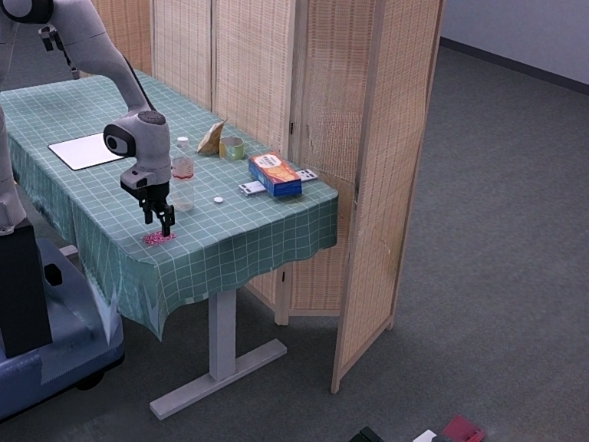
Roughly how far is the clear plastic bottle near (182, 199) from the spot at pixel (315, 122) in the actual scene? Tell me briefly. About 1.9 ft.
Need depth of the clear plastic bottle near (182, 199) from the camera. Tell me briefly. Estimated at 6.6 ft.
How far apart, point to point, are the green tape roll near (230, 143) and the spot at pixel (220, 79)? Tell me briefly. Estimated: 1.1 ft.
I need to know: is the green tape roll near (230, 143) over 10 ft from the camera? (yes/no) no
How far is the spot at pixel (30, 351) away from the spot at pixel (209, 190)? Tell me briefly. Roughly 2.5 ft in a straight line.
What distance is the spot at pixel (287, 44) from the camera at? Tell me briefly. That's 7.3 ft.
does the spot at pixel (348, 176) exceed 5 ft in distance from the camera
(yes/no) yes
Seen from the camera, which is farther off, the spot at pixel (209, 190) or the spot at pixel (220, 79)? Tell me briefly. The spot at pixel (220, 79) is farther.
